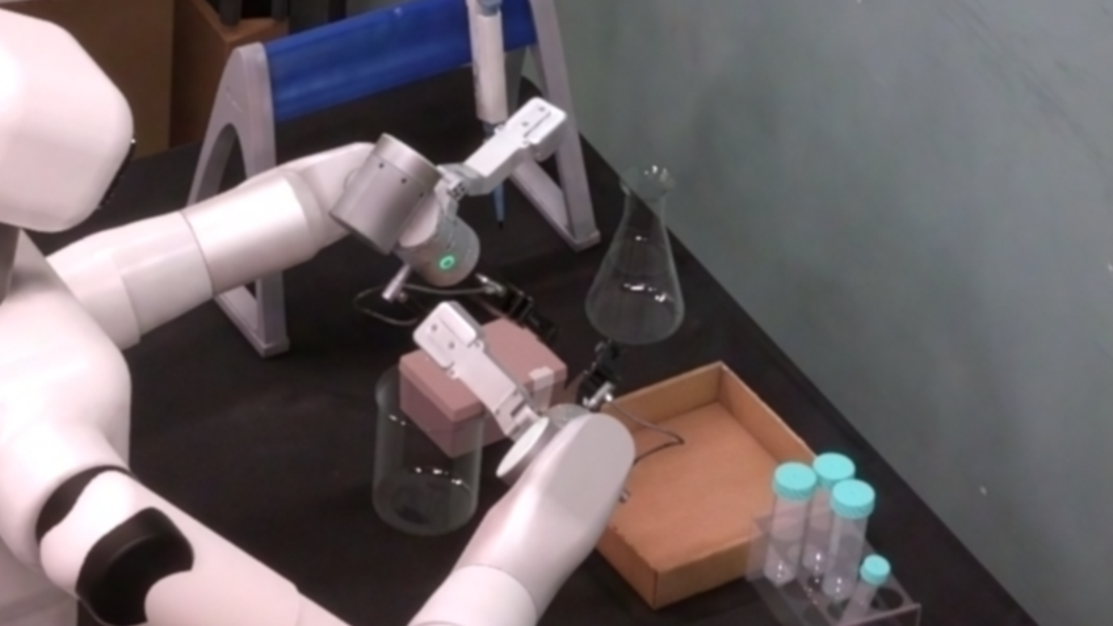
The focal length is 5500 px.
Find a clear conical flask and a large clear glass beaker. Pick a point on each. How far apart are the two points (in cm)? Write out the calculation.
Clear conical flask: pixel (631, 311), depth ≈ 472.0 cm
Large clear glass beaker: pixel (421, 429), depth ≈ 444.6 cm
Gap across the image ≈ 19.2 cm
Depth gap = 472.0 - 444.6 = 27.4 cm
Distance = √(gap across the image² + depth gap²) = √(19.2² + 27.4²) = 33.5 cm
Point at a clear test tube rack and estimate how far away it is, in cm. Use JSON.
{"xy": [811, 612], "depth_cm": 447.7}
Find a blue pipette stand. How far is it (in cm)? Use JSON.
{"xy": [324, 64], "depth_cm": 461.8}
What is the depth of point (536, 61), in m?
4.752
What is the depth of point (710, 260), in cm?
543.0
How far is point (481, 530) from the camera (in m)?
4.141
